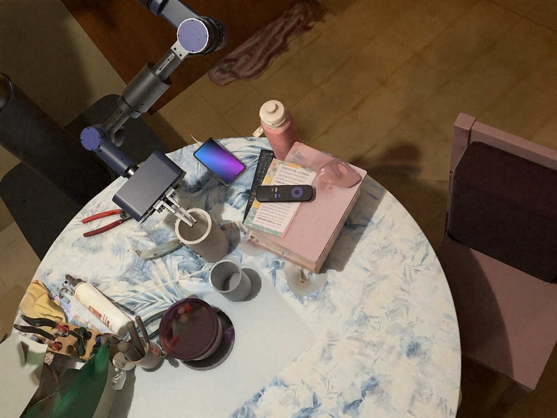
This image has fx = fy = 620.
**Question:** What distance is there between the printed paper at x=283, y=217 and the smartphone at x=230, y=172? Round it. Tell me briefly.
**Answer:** They're about 29 centimeters apart.

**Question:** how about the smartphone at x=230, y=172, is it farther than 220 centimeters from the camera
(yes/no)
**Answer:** No.

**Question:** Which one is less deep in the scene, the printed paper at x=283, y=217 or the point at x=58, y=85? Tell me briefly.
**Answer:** It's the printed paper at x=283, y=217.

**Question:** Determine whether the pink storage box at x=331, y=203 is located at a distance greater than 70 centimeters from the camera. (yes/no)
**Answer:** Yes.

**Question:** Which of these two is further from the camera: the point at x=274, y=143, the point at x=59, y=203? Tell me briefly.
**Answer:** The point at x=59, y=203 is deeper.

